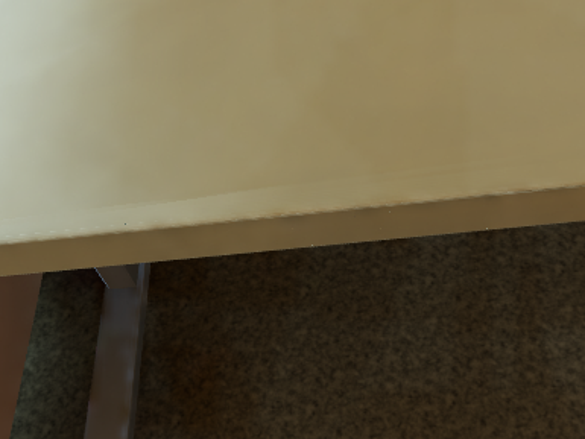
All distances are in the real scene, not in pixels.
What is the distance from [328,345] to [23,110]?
29.72 inches

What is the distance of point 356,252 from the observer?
3.551ft

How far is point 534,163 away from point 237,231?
0.366 ft

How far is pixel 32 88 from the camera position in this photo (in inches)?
11.85

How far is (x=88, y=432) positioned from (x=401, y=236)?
80.1cm

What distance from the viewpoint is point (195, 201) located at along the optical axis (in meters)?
0.25

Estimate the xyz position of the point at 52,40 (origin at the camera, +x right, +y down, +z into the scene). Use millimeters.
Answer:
(-116, -86, 321)

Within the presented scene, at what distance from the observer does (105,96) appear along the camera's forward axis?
29.2 centimetres

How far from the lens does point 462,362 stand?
94.5cm

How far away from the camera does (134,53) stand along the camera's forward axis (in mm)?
307

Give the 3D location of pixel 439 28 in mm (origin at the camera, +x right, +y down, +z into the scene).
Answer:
(64, -82, 292)

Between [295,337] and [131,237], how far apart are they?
2.543 ft

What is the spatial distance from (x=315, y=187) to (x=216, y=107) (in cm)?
6.3

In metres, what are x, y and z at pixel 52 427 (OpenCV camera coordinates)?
(-0.363, 0.315, 0.957)

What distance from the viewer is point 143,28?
1.042 ft

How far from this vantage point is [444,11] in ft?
0.98

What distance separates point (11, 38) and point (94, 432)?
2.376ft

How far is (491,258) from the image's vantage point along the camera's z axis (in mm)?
1045
